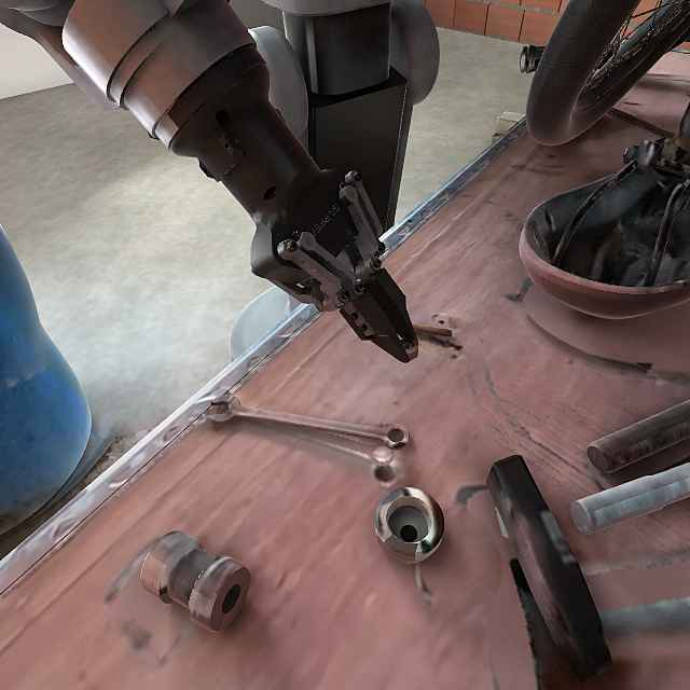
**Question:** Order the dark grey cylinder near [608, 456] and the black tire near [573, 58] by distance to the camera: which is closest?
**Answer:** The dark grey cylinder

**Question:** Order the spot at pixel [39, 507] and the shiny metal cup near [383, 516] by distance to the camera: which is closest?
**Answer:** The shiny metal cup near [383, 516]

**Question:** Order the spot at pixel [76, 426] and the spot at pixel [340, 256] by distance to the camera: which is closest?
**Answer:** The spot at pixel [340, 256]

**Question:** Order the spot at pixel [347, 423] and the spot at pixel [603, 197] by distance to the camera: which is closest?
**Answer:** The spot at pixel [347, 423]

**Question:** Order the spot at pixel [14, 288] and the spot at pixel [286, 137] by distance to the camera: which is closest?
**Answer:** The spot at pixel [286, 137]

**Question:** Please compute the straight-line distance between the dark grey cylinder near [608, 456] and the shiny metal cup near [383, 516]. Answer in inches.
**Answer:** About 5.6 inches

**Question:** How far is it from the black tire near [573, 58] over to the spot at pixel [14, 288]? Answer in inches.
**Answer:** About 41.0 inches

